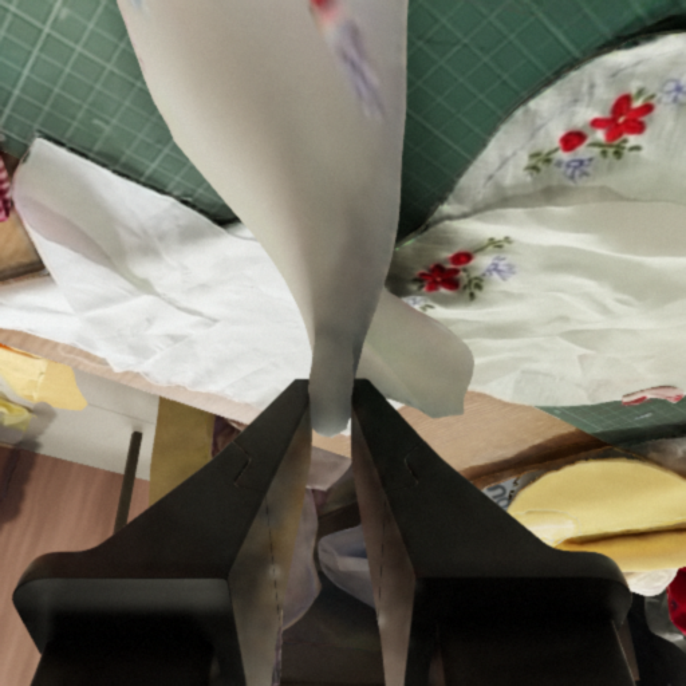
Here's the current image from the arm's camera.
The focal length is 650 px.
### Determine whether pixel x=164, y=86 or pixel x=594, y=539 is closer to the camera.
pixel x=164, y=86

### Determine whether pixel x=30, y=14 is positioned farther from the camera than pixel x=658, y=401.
no

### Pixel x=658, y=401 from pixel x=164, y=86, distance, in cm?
35.9 cm

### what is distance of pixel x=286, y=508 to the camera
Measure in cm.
12.0 cm

